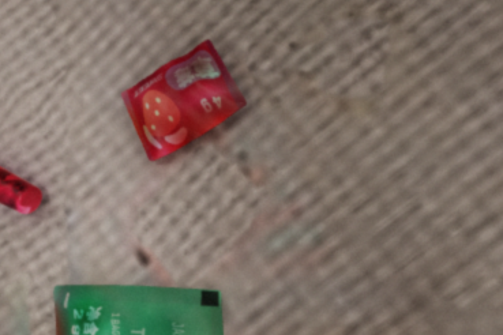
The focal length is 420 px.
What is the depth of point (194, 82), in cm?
20.1
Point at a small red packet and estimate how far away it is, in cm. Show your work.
Location: (171, 100)
Edges: (135, 128), (228, 72)
Size in pixels = sqrt((228 - 135)^2 + (128 - 72)^2) = 109 px
True size ≈ 5.5 cm
Distance from the camera = focal length * true size / size in pixels = 420 * 5.5 / 109 = 21.2 cm
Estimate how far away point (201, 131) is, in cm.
20.5
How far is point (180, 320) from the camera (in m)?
0.20
